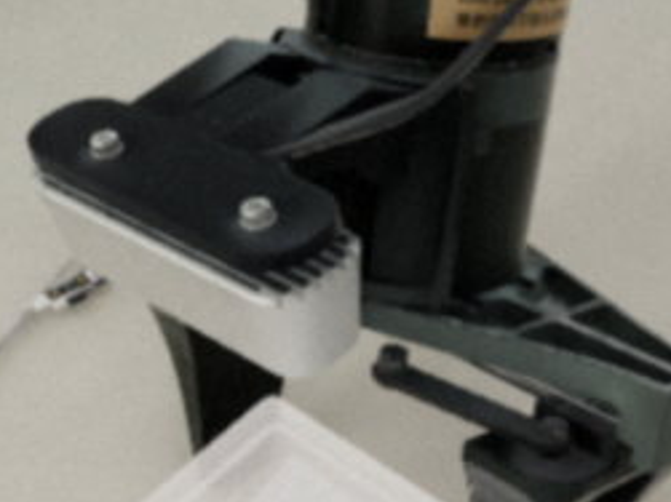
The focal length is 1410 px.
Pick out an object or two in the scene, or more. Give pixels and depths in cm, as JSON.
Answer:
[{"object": "thin cable", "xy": [41, 303], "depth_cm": 47.5}]

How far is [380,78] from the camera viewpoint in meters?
0.298

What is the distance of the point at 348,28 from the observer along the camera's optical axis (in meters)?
0.306

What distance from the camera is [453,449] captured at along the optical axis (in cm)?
41.5

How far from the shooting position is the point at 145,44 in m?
0.590

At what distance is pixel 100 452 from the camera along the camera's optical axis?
1.403ft

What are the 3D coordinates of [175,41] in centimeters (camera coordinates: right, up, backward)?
(-6.7, 8.6, -58.8)

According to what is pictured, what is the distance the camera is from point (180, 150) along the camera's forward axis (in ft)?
0.917

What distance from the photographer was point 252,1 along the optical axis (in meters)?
0.603

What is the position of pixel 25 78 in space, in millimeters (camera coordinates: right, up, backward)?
(-129, 72, -582)

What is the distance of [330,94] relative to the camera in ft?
0.939

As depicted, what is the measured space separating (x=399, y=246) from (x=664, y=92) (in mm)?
245
